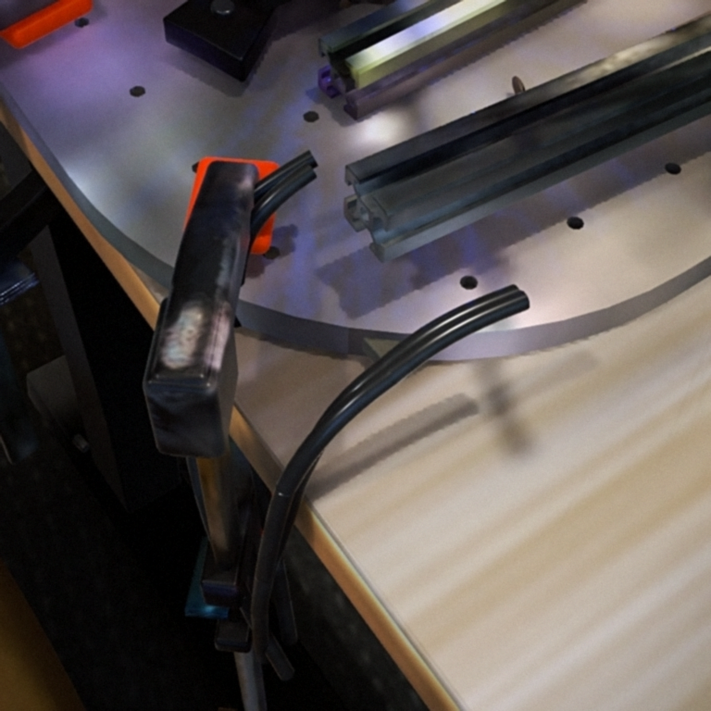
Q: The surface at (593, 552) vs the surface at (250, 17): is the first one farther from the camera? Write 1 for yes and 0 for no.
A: 0
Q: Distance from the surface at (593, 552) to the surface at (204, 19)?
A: Roughly 20.1 centimeters.
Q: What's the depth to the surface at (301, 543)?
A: It's roughly 107.0 centimeters from the lens.
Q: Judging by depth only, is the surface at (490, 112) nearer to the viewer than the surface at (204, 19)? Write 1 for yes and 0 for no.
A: 1
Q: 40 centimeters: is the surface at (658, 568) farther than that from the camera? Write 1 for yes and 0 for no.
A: 0
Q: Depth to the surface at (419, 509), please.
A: Somewhere near 27.6 centimeters.
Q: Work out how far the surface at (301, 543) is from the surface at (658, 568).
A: Estimated: 82.2 centimeters.
